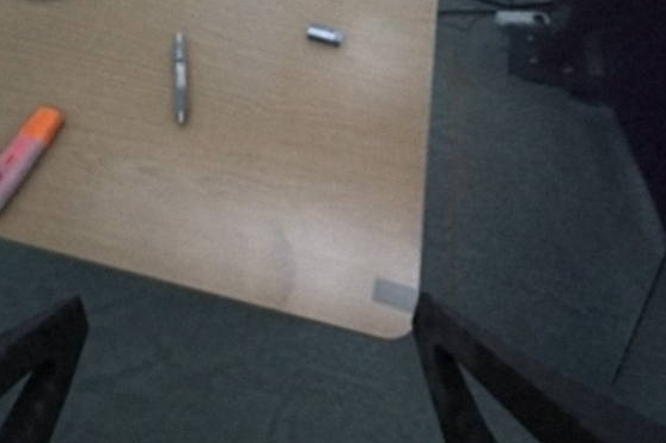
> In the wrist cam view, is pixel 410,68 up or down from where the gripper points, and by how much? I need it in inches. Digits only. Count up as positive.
+0.3
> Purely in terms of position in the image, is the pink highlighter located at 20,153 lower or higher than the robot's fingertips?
higher
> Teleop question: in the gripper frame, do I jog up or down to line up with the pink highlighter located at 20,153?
down
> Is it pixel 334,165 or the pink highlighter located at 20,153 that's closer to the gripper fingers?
pixel 334,165
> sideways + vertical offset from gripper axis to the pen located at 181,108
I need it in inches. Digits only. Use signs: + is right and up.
(-3.5, -0.7)
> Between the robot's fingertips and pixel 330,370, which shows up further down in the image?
pixel 330,370
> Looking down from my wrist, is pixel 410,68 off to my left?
no
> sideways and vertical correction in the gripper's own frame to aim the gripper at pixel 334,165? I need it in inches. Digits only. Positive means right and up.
(+2.9, -2.8)
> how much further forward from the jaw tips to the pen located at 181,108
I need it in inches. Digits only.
12.2
